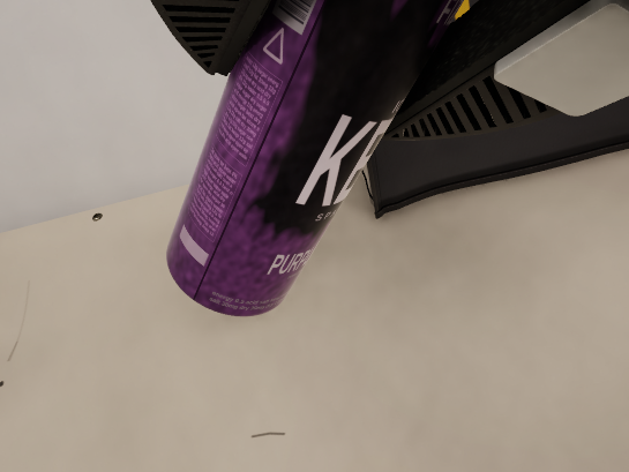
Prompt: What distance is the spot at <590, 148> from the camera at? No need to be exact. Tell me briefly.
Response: Its depth is about 44 centimeters.

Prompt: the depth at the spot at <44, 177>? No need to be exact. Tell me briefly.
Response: 53 centimeters.

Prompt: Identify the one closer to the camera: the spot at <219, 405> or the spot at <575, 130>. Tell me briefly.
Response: It looks like the spot at <219, 405> is nearer.

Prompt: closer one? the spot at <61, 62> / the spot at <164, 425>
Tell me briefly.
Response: Going with the spot at <164, 425>.

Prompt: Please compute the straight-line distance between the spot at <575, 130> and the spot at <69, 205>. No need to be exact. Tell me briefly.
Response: Somewhere around 56 centimeters.

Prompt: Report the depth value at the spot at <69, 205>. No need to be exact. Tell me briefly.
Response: That's 57 centimeters.

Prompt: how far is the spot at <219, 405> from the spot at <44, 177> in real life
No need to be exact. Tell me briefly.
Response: Best guess: 35 centimeters.

